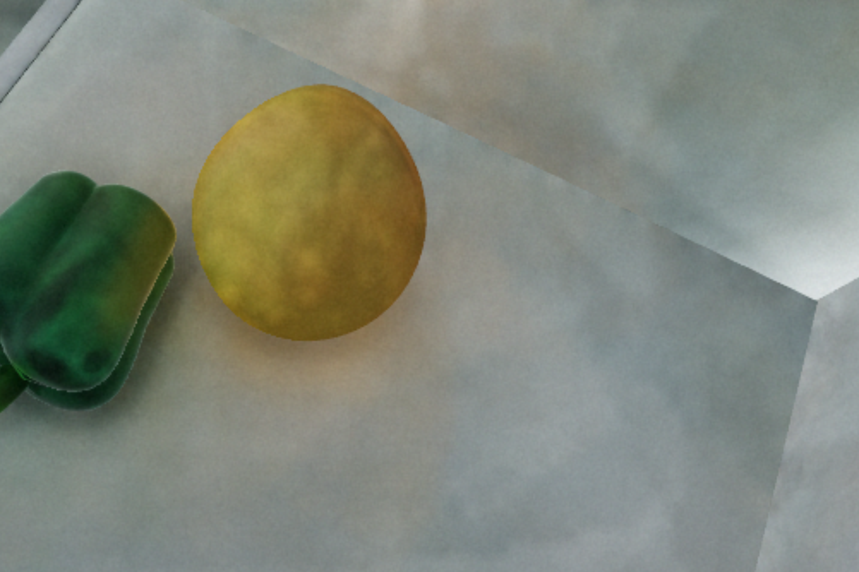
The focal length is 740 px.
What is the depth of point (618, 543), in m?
0.23
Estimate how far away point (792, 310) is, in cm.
26.1
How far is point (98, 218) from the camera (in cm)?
19.0
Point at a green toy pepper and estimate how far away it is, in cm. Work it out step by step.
Position in the image: (60, 262)
Endpoints: (53, 171), (53, 407)
Span in pixels = 407 − 171 = 236 px
Physical span ≈ 6.2 cm
Distance = focal length × physical span ÷ span in pixels = 740 × 6.2 ÷ 236 = 19.4 cm
